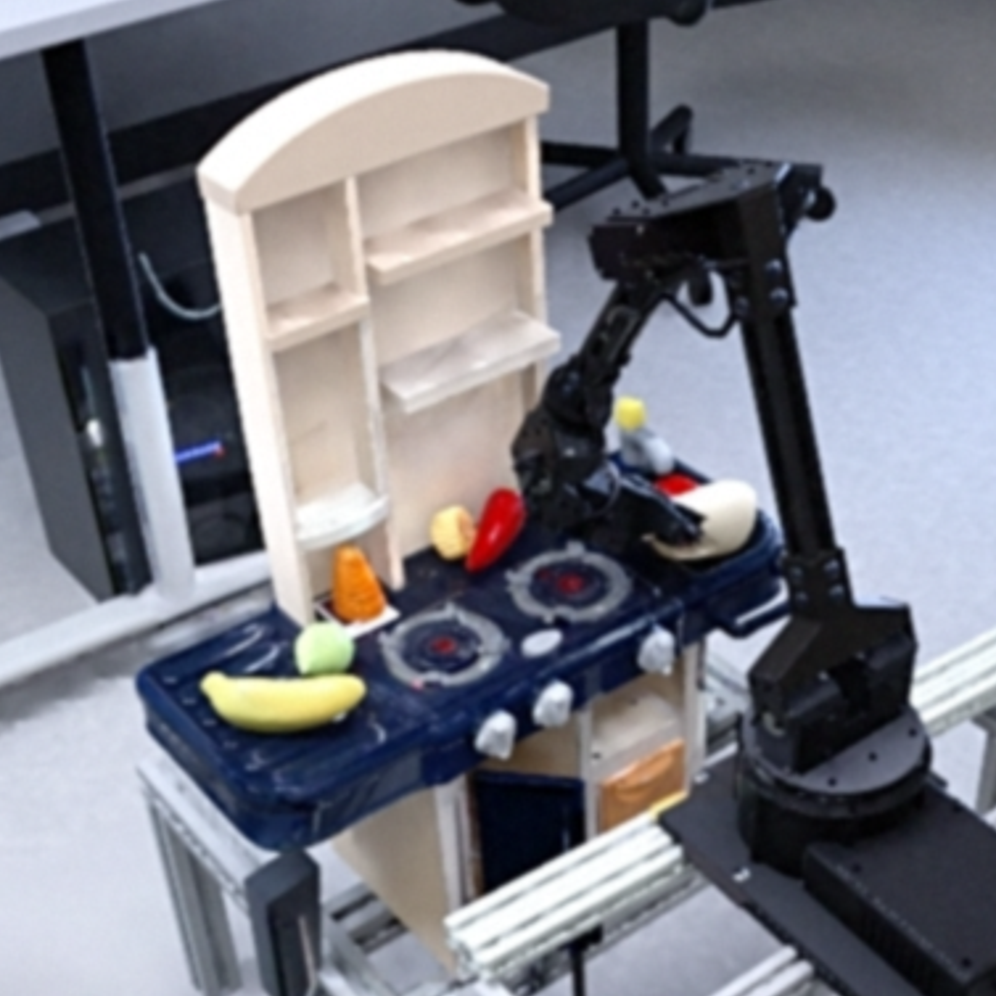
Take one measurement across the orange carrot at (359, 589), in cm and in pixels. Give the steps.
Actual size ≈ 5.2 cm
Edges: (359, 552), (359, 623)
Size in the image = 623 - 552 = 71 px
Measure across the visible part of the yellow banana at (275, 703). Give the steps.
Actual size ≈ 9.3 cm
Edges: (211, 702), (356, 705)
Size in the image = sqrt((356 - 211)^2 + (705 - 702)^2) = 145 px
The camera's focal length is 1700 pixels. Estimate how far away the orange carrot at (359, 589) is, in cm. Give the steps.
Depth = focal length * actual size / size in the image = 1700 * 5.2 / 71 = 124.5 cm
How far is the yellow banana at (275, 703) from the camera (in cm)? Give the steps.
Depth = focal length * actual size / size in the image = 1700 * 9.3 / 145 = 109.0 cm
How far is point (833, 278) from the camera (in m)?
2.693
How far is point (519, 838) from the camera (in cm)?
116.3
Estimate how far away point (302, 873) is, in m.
1.201
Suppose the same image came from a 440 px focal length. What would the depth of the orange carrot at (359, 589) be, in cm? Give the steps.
Depth = focal length * actual size / size in the image = 440 * 5.2 / 71 = 32.2 cm
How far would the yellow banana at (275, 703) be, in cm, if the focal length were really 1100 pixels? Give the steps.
Depth = focal length * actual size / size in the image = 1100 * 9.3 / 145 = 70.6 cm
